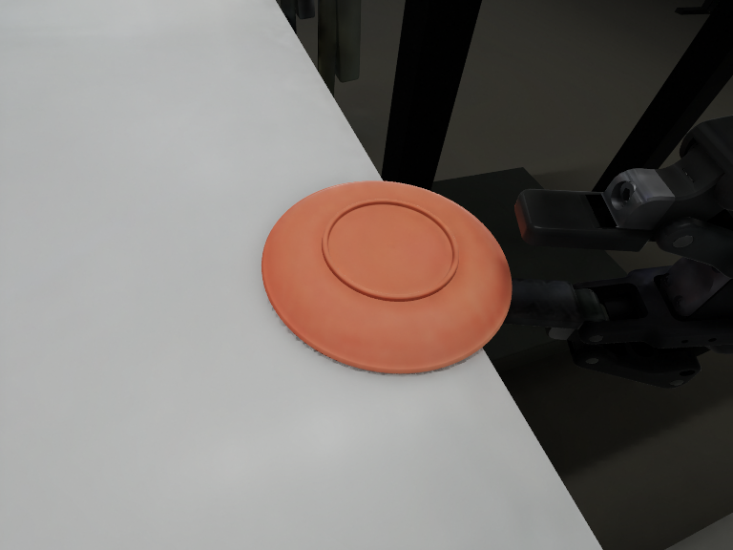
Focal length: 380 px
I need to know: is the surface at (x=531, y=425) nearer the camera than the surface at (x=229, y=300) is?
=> no
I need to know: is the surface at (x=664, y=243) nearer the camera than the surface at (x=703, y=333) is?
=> yes
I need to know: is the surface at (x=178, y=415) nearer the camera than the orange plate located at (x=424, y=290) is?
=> yes
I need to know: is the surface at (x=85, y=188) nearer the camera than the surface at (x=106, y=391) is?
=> no
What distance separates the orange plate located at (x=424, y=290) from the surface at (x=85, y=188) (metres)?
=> 0.150 m
